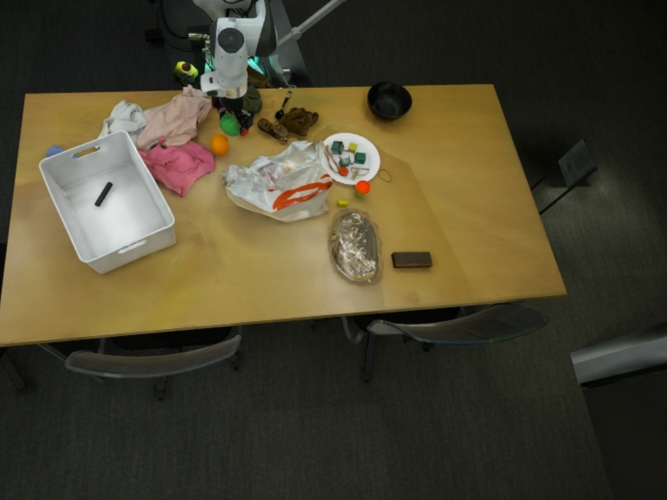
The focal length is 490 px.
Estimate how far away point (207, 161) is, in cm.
171.3
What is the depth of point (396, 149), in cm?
182.8
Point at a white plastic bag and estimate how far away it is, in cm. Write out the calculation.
Location: (295, 187)
Opposite edges: (228, 196), (328, 173)
Span in the image = sqrt((328 - 228)^2 + (196 - 173)^2) = 103 px
Physical span ≈ 33.7 cm
Depth = focal length * physical span / span in the image = 490 * 33.7 / 103 = 160.3 cm
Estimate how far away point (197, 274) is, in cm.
154.6
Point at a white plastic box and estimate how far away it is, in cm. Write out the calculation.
Location: (109, 245)
Opposite edges: (84, 143), (135, 259)
Span in the image = sqrt((135 - 84)^2 + (259 - 143)^2) = 127 px
Physical span ≈ 39.7 cm
Depth = focal length * physical span / span in the image = 490 * 39.7 / 127 = 153.2 cm
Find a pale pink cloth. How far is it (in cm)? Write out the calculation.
Location: (190, 106)
Opposite edges: (162, 105), (185, 143)
Span in the image = sqrt((185 - 162)^2 + (143 - 105)^2) = 44 px
Physical span ≈ 16.6 cm
Depth = focal length * physical span / span in the image = 490 * 16.6 / 44 = 184.9 cm
